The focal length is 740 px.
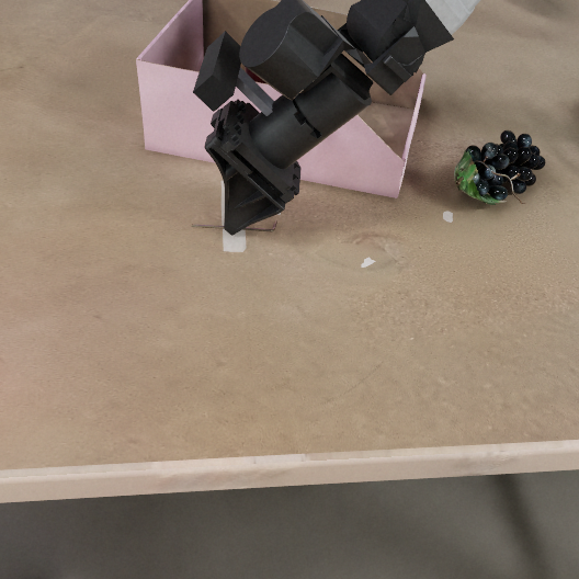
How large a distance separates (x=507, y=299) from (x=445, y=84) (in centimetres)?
43.4

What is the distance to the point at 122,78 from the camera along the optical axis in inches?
39.70

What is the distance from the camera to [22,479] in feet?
1.859

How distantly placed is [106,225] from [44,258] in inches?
3.00

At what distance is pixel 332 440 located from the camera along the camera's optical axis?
60.6 centimetres

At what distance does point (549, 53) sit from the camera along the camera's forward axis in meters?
1.147

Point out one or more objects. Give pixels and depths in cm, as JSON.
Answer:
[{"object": "dark grapes", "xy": [514, 165], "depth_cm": 84.5}]

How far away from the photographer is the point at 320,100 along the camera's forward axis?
0.656m

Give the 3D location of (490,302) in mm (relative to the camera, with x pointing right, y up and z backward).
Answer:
(198, -12, -735)

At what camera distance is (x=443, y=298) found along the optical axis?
0.735 metres

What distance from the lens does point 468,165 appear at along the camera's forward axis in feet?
2.675

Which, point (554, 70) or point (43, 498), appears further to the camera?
point (554, 70)

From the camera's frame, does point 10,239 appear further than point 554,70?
No

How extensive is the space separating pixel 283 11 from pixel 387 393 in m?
0.333

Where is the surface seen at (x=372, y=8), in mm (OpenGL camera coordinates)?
(72, 245, -644)

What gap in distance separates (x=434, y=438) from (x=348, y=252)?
23.5 centimetres

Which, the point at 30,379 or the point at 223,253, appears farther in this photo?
the point at 223,253

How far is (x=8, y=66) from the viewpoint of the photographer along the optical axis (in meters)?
1.013
